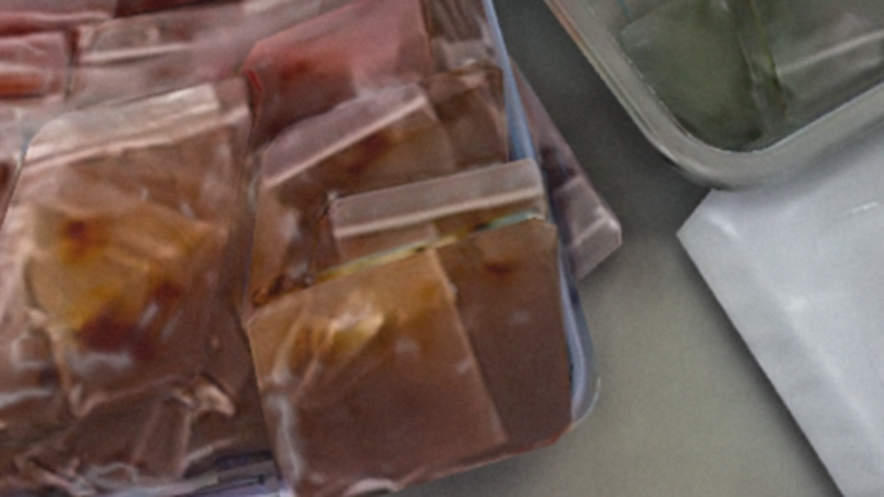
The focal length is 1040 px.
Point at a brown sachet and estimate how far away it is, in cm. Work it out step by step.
Pixel: (389, 347)
Edges: (265, 414), (563, 324)
Size in the image = sqrt((563 - 265)^2 + (414 - 324)^2) = 311 px
Real size ≈ 10.0 cm
Distance = focal length * real size / size in the image = 1040 * 10.0 / 311 = 33.4 cm
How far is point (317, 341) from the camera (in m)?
0.328
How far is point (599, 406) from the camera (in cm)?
37.8
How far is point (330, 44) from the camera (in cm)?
35.6
